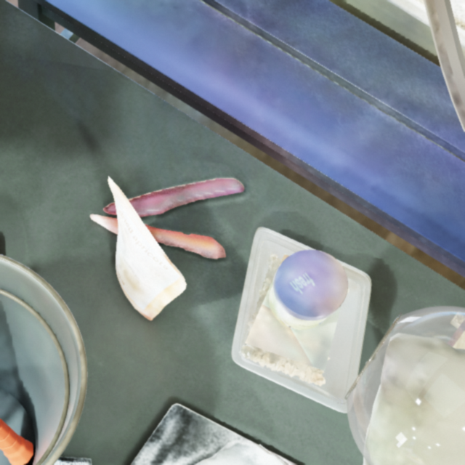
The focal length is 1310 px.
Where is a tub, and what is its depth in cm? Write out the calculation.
Location: (297, 291)
Endpoints: (273, 284), (348, 284)
Span in pixels = 348 − 273 = 75 px
Actual span ≈ 8.8 cm
Depth = focal length × actual span ÷ span in pixels = 1310 × 8.8 ÷ 75 = 153.7 cm
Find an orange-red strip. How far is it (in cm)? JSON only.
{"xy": [180, 239], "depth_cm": 167.0}
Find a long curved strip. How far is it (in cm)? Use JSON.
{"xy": [192, 192], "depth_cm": 169.9}
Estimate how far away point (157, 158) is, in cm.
172.3
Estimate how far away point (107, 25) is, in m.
2.17
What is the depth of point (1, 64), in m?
1.76
